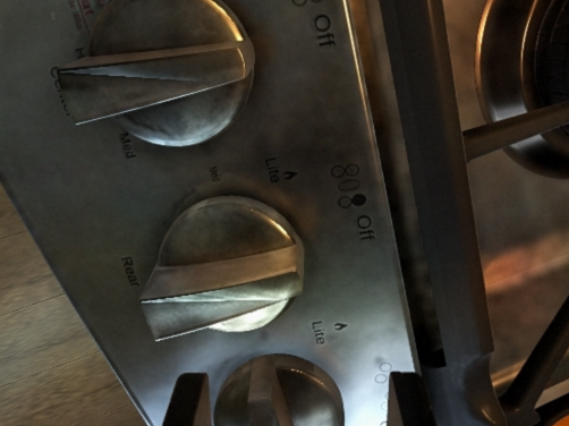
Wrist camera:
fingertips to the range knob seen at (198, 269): 72 millimeters
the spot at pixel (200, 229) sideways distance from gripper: 35 millimeters left
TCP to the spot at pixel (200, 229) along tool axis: 68 millimeters
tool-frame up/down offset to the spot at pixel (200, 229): 14 millimeters up
